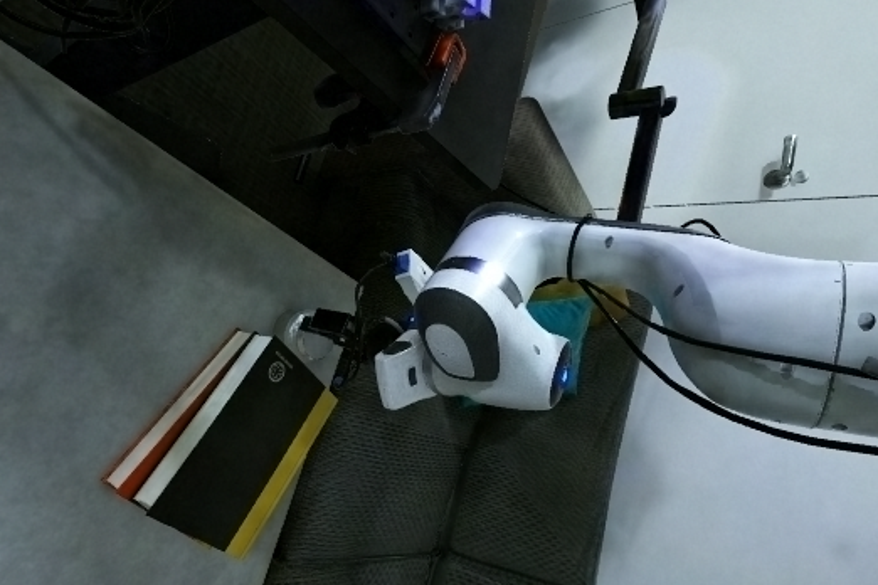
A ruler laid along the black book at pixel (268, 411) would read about 24.1 cm.
